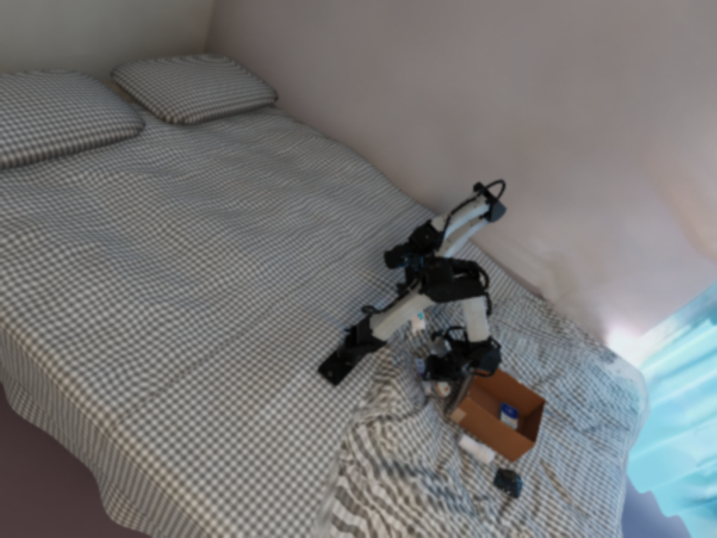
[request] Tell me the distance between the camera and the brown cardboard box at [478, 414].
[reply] 1.30 m
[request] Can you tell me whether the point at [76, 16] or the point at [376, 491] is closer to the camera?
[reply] the point at [376, 491]
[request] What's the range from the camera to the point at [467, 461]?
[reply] 1.26 m
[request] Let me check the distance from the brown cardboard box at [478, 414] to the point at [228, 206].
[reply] 1.05 m
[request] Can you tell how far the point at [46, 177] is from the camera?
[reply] 1.39 m
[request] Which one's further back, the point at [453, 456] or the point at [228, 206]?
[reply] the point at [228, 206]
